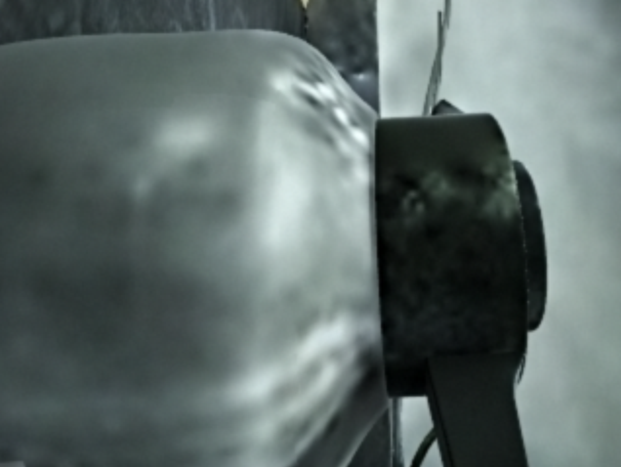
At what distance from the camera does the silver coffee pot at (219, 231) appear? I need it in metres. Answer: 0.123 m
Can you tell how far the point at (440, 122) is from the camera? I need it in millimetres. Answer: 167 mm
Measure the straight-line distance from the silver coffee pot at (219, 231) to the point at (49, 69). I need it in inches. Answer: 2.8 in
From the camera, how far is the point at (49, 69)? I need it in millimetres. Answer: 151 mm
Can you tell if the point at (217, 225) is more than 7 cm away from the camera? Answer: yes
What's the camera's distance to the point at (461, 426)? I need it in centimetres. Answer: 14.1 cm
